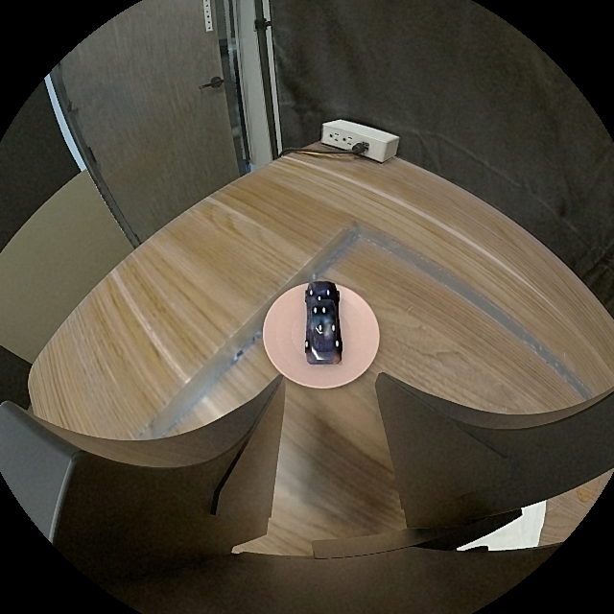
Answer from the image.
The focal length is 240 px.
depth of the white box at (382, 144) (cm)	34
straight-line distance the spot at pixel (476, 342) to the white box at (382, 144) (cm)	35
far object the spot at pixel (476, 342) vs the spot at pixel (170, 178)	spot at pixel (170, 178)
viewer distance to the spot at pixel (520, 389) (cm)	17
